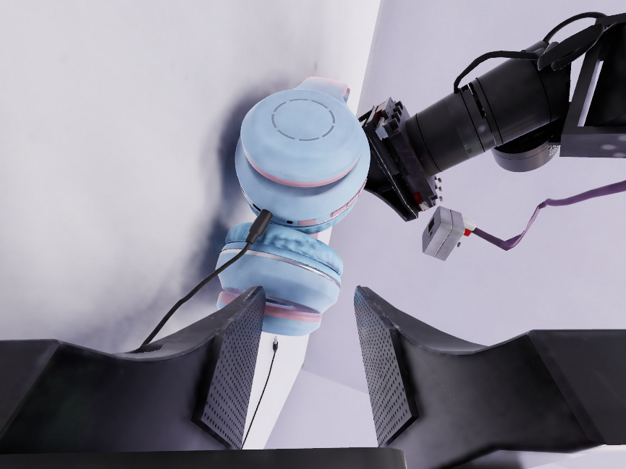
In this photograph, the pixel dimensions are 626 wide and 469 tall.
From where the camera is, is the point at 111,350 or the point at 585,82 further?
the point at 585,82

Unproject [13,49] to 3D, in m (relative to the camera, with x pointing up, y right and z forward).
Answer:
(0.045, -0.073, 0.077)

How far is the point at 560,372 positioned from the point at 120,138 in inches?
5.26

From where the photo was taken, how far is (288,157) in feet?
0.467

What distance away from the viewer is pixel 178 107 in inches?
5.18

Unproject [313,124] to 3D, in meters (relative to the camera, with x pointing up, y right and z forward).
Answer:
(0.056, 0.000, 0.153)

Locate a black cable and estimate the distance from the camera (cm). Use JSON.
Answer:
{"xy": [227, 263], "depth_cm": 14.9}

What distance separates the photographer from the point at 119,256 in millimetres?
121

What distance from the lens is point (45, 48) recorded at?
83 mm

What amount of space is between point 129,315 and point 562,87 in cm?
29.2

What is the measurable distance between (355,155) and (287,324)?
0.096 meters

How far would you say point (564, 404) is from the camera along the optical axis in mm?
30

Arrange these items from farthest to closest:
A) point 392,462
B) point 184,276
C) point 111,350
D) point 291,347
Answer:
point 291,347, point 184,276, point 111,350, point 392,462

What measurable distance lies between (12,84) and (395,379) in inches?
5.01

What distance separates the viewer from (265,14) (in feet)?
0.579

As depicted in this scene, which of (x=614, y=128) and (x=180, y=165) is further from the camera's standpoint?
(x=614, y=128)

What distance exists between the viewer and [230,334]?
9.2cm

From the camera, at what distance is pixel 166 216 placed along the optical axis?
14.1cm
